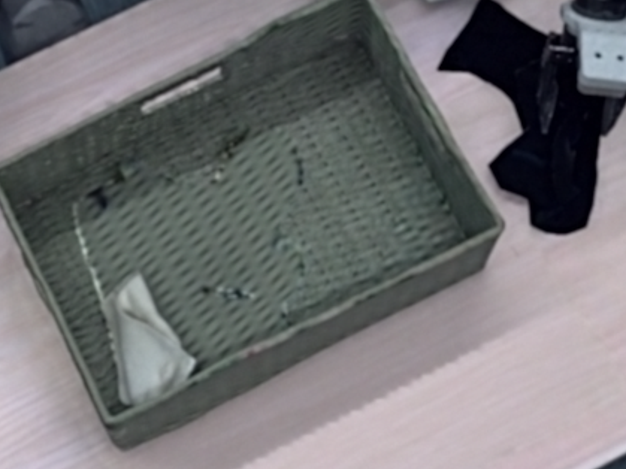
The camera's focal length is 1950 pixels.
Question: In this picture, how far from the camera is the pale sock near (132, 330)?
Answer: Roughly 1.73 metres

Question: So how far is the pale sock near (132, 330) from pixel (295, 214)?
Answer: Roughly 0.19 metres

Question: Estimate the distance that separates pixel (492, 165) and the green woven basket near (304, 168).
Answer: Roughly 0.17 metres

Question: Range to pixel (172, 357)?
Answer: Roughly 1.72 metres

